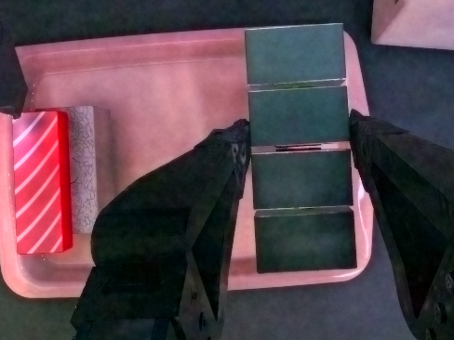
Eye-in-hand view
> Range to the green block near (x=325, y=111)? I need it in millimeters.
138
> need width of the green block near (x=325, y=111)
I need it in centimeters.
2.2
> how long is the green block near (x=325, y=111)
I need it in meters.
0.037
